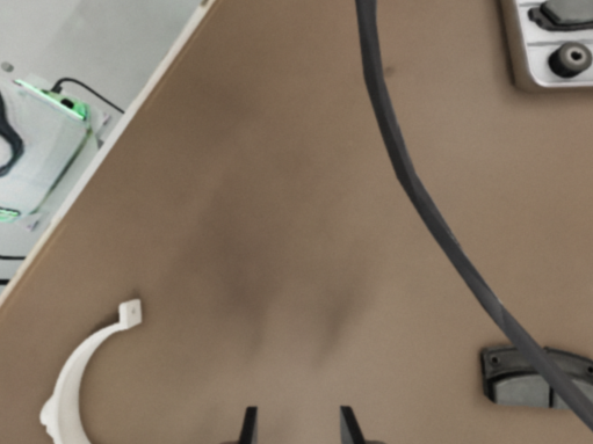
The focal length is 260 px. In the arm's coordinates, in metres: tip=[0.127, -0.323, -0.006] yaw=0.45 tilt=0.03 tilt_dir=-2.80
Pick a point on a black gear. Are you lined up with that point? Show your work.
Black gear: at (563, 65)
Spot straight below the gripper: (297, 379)
Error right in the picture ~ 0.241 m
Error up in the picture ~ 0.273 m
Picture right, in the arm's axes = (cos(yaw), sin(yaw)) = (cos(0.45), sin(0.45)) = (0.900, 0.435)
Picture up, in the arm's axes = (-sin(yaw), cos(yaw)) = (-0.435, 0.900)
Move = error right * picture right + error up * picture up = 0.241 * (0.900, 0.435) + 0.273 * (-0.435, 0.900) = (0.098, 0.351) m
Target = tip + move = (0.127, -0.323) + (0.098, 0.351) = (0.225, 0.028) m
Distance to move = sqrt(0.098**2 + 0.351**2) = 0.364 m
Lined up (within 0.02 m)? 0.364 >= 0.02, so no
